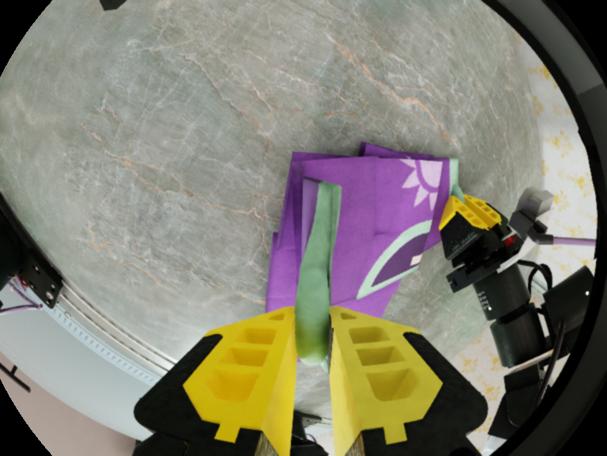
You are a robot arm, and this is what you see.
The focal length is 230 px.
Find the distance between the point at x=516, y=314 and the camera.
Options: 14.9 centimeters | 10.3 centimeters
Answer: 14.9 centimeters
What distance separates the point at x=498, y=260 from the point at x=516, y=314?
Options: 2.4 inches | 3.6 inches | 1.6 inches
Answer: 2.4 inches
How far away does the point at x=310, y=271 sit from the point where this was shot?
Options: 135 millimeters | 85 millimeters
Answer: 85 millimeters
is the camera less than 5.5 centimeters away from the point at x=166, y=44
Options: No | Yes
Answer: No
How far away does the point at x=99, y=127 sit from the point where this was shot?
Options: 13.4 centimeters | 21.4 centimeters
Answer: 13.4 centimeters
